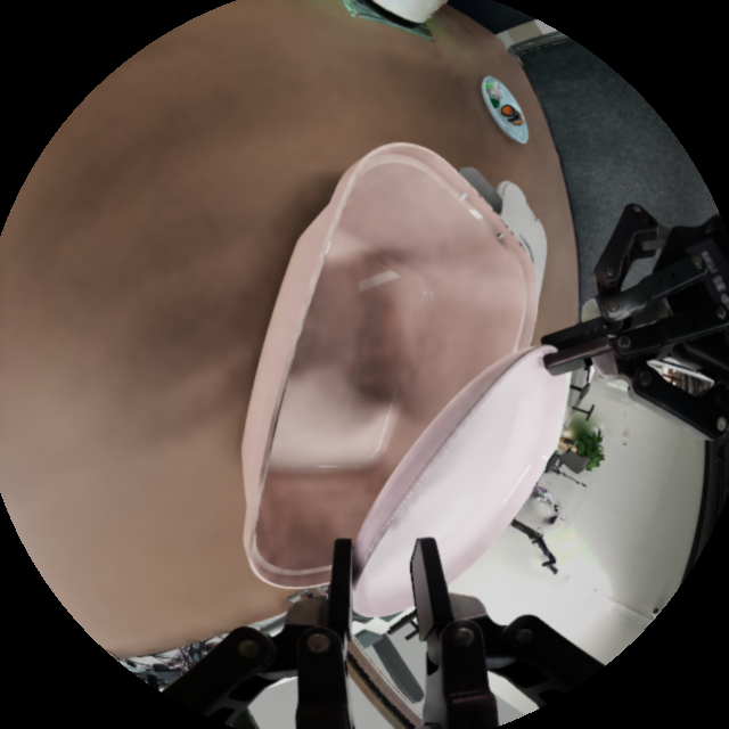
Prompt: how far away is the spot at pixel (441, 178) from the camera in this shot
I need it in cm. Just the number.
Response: 14.5

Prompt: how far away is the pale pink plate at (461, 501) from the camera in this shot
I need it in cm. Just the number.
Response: 13.9

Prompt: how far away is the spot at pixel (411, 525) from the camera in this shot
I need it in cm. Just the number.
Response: 11.5

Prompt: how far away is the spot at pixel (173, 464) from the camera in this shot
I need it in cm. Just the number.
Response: 21.2

